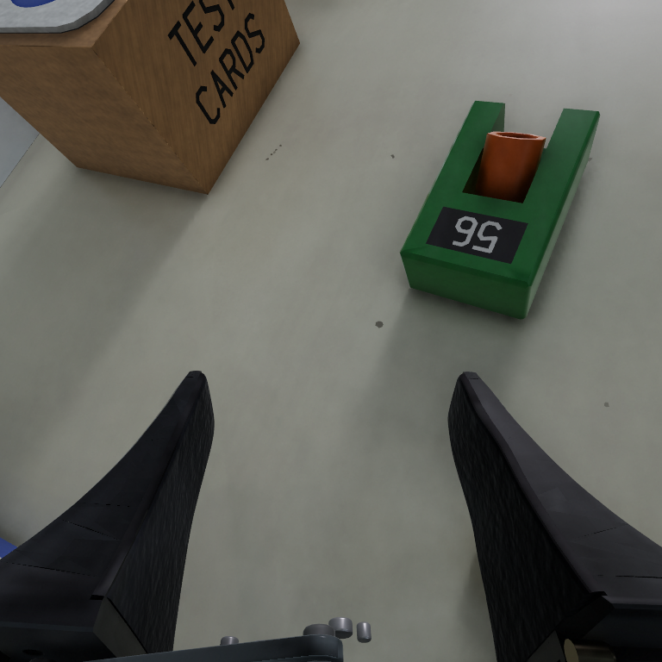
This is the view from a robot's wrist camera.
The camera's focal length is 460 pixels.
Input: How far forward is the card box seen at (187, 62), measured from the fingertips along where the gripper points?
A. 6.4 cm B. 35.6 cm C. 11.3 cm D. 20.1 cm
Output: D. 20.1 cm
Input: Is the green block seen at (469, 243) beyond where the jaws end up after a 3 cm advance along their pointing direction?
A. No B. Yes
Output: B. Yes
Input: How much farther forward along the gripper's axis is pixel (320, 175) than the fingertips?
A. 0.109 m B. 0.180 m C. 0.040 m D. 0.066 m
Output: B. 0.180 m
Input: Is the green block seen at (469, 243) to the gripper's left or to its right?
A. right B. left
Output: A. right
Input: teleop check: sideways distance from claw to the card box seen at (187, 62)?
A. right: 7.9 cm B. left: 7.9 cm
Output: B. left: 7.9 cm
